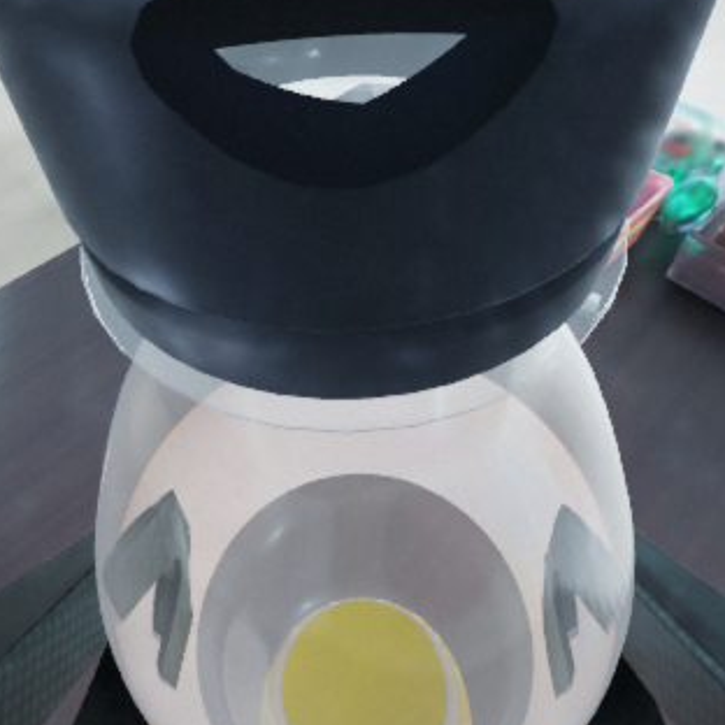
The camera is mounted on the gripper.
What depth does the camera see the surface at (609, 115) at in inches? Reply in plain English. Close to 0.7 inches.
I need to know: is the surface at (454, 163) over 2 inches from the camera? Nope
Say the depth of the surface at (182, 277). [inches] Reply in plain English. Around 0.8 inches.
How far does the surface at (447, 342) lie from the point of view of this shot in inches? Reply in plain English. Somewhere near 0.9 inches.
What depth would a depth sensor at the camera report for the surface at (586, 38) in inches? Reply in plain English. About 0.6 inches from the camera.
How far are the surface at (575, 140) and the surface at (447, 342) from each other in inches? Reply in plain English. I'd say 0.3 inches.
